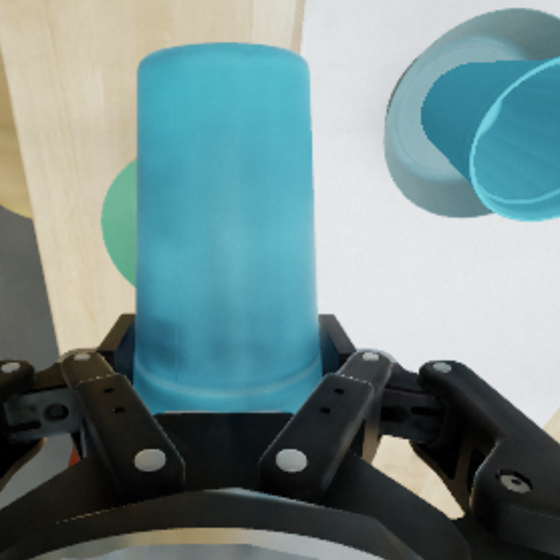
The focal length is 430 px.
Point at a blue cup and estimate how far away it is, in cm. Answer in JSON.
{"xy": [500, 146], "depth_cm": 28.4}
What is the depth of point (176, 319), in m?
0.131
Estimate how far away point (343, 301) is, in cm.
39.0
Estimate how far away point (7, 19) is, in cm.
29.5
